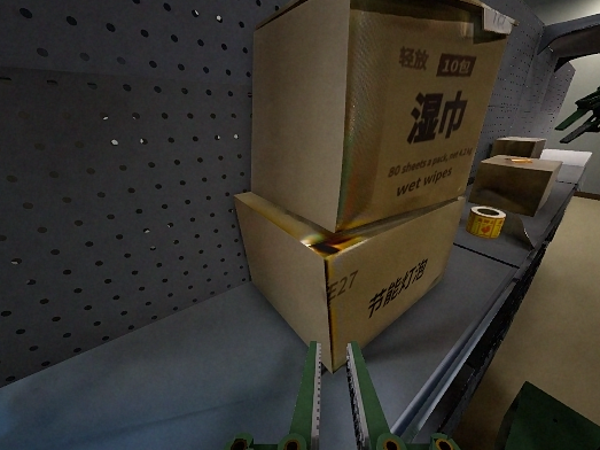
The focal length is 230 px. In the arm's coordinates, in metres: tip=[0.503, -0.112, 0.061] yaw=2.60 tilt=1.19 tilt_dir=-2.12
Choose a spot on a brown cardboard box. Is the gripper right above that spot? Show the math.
Brown cardboard box: at (363, 138)
Where the gripper would land: (331, 427)
Error right in the picture ≈ 0.024 m
Error up in the picture ≈ 0.083 m
Picture right, in the arm's axes = (cos(yaw), sin(yaw)) = (cos(2.60), sin(2.60)) = (-0.857, 0.516)
Picture up, in the arm's axes = (-sin(yaw), cos(yaw)) = (-0.516, -0.857)
Move = error right · picture right + error up · picture up = 0.024 · (-0.857, 0.516) + 0.083 · (-0.516, -0.857) = (-0.063, -0.059) m
Goal = tip + move = (0.503, -0.112) + (-0.063, -0.059) = (0.440, -0.171) m
Distance to move = √((-0.063)² + (-0.059)²) = 0.086 m
Lined up (within 0.02 m)? 0.086 ≥ 0.02, so no
